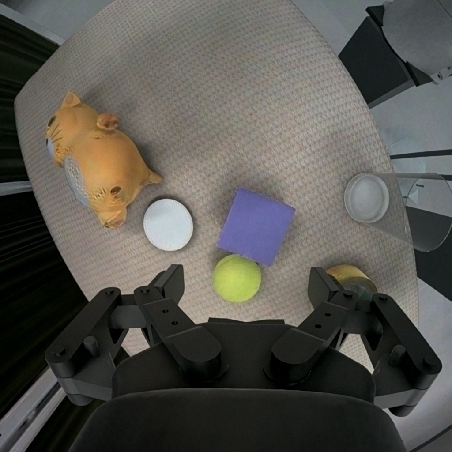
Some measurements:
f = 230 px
Let me know if the white round lid or the purple cube is nearer to the fingertips.
The purple cube.
up or down in the cam view to aim at the orange plush toy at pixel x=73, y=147
Up.
right shift needed to reach the orange plush toy? Reply YES or NO.
NO.
How far do the arm's fingertips sit from the spot at pixel x=365, y=284 in millimetres?
224 mm.
aim check on the tennis ball, tolerance 30 mm
Reply YES or NO.
NO.
In the image from the wrist camera, what shift lines the gripper up on the spot at pixel x=107, y=180 in millimetres?
157 mm to the left and 69 mm up.
From where this photo was taken, how far away is the tennis ball in millimetres?
272 mm.
